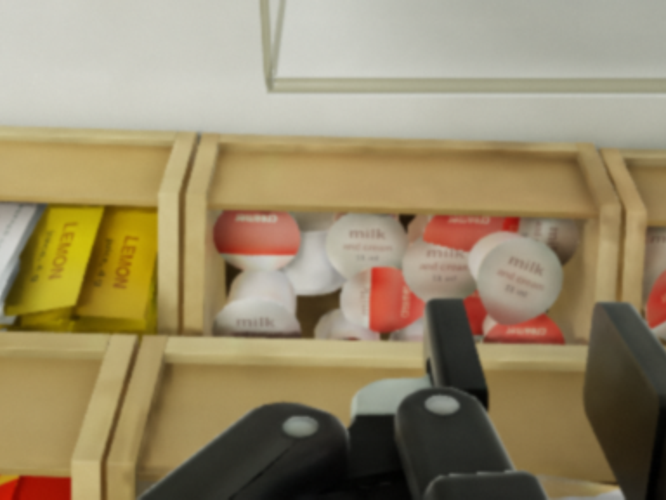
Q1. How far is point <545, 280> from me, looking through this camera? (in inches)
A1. 13.9in

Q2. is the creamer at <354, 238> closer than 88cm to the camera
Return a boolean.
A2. true

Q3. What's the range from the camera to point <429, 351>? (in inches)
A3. 5.9in

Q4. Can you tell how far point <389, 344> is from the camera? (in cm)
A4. 28.0cm

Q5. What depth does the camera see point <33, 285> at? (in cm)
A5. 34.1cm

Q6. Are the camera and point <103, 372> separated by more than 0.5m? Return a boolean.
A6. false

